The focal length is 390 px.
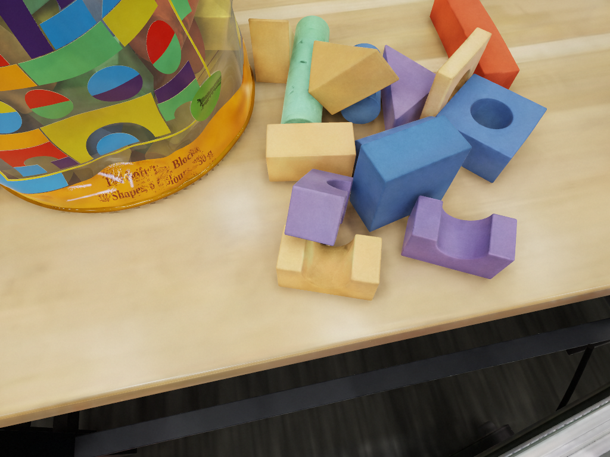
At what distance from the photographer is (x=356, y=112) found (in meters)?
0.388

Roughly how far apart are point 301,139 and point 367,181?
78mm

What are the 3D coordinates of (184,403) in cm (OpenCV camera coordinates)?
(-37.3, 54.2, 121.4)

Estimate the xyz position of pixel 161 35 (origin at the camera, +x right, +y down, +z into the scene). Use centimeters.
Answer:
(-9.4, -12.7, 25.8)

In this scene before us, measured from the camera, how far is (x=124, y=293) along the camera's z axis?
313 mm

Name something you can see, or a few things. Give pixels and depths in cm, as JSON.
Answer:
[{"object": "orange triangle block", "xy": [349, 73], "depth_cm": 33.9}, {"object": "blue block", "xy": [423, 156], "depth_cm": 28.4}, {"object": "yellow wooden block", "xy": [311, 260], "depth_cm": 30.8}, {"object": "purple arch block", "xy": [433, 231], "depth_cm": 29.6}]

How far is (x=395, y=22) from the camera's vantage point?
480 mm

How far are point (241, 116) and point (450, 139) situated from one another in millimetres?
197

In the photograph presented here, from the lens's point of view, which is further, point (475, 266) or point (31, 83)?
point (475, 266)

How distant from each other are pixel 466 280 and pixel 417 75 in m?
0.201

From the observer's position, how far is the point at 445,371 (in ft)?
3.000

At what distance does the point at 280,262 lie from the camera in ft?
0.938

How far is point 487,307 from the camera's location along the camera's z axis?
31.0 cm

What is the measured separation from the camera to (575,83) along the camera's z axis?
431 mm

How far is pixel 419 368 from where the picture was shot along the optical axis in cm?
91.8

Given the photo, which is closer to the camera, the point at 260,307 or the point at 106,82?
the point at 106,82

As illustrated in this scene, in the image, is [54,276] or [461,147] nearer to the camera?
[461,147]

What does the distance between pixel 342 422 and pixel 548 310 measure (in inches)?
32.51
